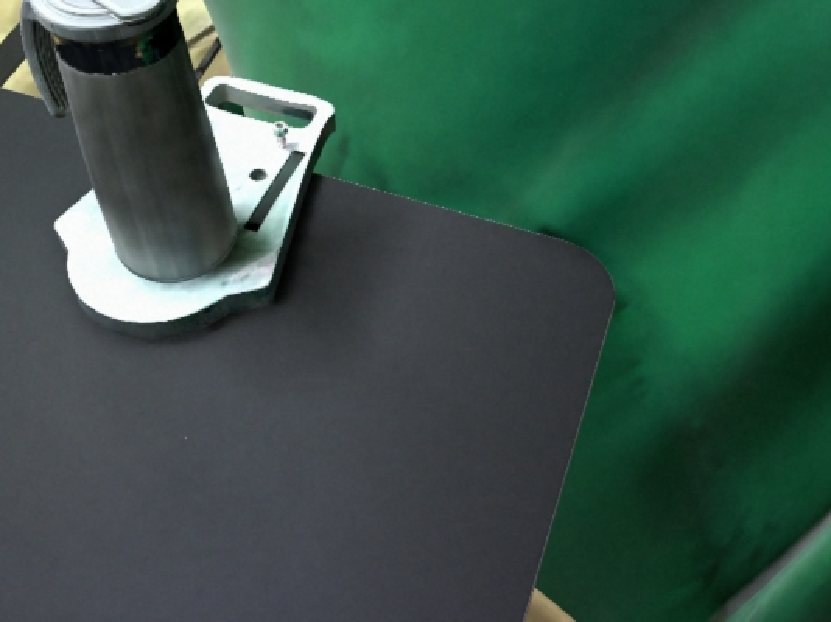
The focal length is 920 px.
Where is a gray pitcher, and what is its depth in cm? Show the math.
Pixel: (140, 111)
Edges: (79, 145), (205, 108)
Span in pixels = sqrt((205 - 79)^2 + (145 - 108)^2) = 131 px
Real span ≈ 8.6 cm
Depth = focal length * real span / span in pixels = 920 * 8.6 / 131 = 60.4 cm
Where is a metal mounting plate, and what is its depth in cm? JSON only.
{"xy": [252, 181], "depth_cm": 77.3}
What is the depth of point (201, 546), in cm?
59.0
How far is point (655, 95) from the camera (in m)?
0.59
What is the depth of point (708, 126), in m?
0.57
